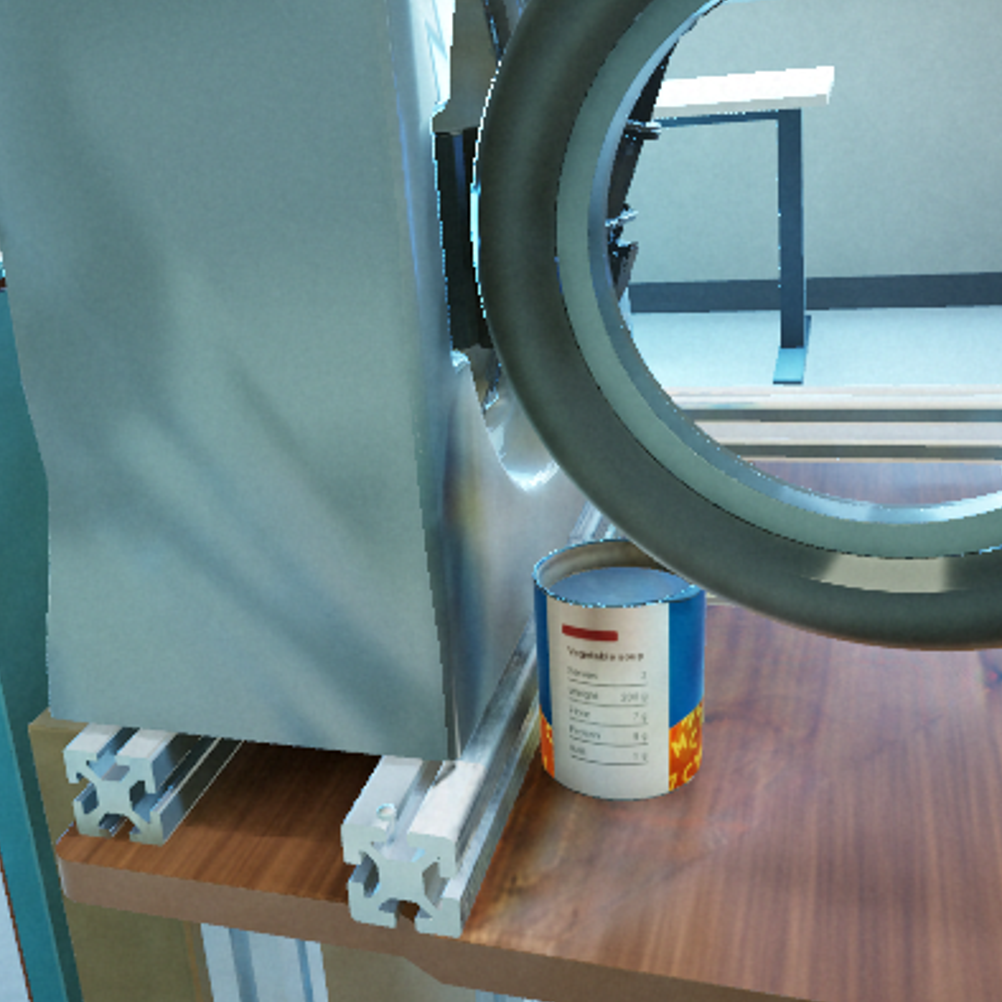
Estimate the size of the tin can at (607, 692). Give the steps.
Actual size ≈ 6.2 cm
Edges: (539, 690), (704, 695)
Size in the image = √((704 - 539)² + (695 - 690)²) = 165 px
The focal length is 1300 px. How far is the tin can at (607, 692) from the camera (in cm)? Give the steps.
Distance from the camera = focal length · actual size / size in the image = 1300 · 6.2 / 165 = 48.8 cm
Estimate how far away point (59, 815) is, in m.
0.692
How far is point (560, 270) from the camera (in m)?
0.422
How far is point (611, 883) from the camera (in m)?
0.452
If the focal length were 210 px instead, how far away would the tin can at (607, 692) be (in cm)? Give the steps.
Distance from the camera = focal length · actual size / size in the image = 210 · 6.2 / 165 = 7.9 cm
